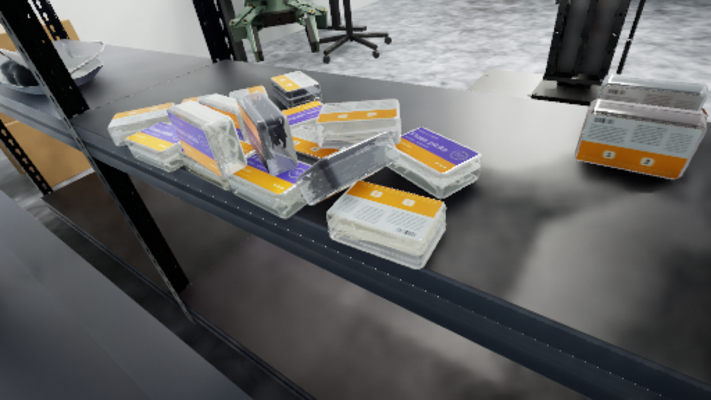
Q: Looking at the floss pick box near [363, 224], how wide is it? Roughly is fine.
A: Approx. 6 cm.
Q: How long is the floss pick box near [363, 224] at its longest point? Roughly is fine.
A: Approx. 9 cm.
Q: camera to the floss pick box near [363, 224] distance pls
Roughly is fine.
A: Approx. 28 cm.
